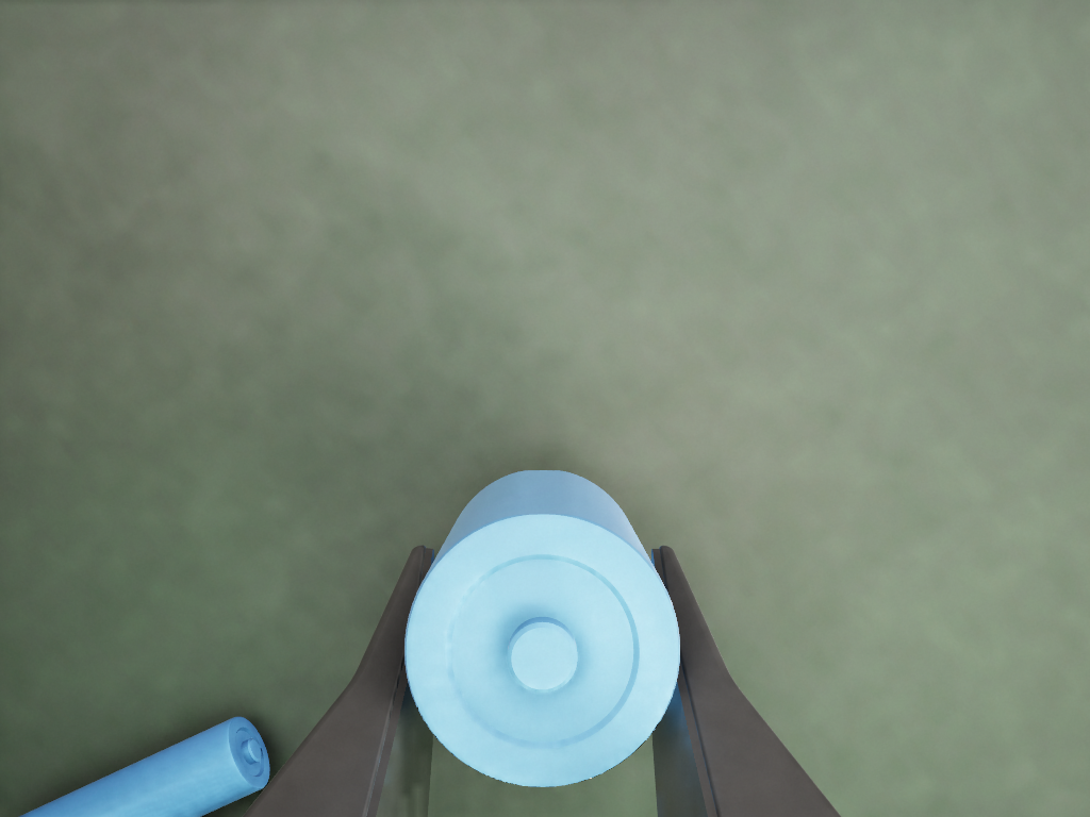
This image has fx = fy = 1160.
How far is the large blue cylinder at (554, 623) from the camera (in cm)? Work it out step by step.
Physical span ≈ 3.2 cm
Edge pixels: (414, 702), (654, 568)
Apparent span = sqrt((654 - 414)^2 + (702 - 568)^2) = 275 px
Distance from the camera = focal length * physical span / apparent span = 1160 * 3.2 / 275 = 13.5 cm
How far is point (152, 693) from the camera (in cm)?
22.4
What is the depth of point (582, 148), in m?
0.21
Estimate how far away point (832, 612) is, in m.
0.21
